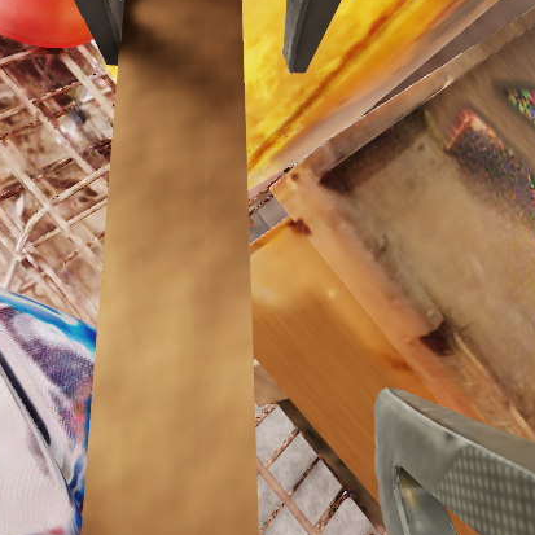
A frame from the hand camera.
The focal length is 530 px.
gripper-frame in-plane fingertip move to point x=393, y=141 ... right 99 mm / up 29 mm
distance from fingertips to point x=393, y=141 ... 251 mm
